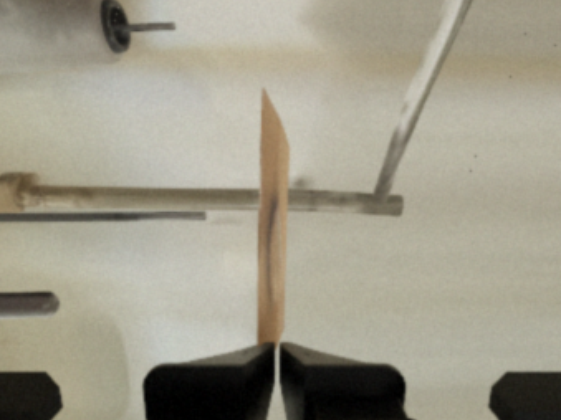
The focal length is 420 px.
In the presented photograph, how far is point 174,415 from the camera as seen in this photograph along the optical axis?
113 mm

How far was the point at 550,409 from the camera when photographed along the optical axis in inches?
3.57

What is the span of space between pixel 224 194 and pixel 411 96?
0.466 feet

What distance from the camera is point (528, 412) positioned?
0.09 metres

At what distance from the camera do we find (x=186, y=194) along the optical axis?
1.007ft

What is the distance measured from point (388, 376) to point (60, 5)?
276 mm

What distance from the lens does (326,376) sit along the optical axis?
113mm

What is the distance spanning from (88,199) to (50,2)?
118 millimetres

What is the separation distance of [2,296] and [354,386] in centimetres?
8.8

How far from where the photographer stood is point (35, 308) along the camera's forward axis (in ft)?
0.22

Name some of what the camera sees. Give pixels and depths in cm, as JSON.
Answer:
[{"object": "brown square sheet", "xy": [267, 119], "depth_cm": 17.2}]

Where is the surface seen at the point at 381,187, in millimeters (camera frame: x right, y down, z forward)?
(70, -13, 296)

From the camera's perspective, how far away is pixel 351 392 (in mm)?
113

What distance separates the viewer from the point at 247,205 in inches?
12.18

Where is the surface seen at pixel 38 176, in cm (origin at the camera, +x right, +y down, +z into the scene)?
(-17.4, -2.2, 31.2)
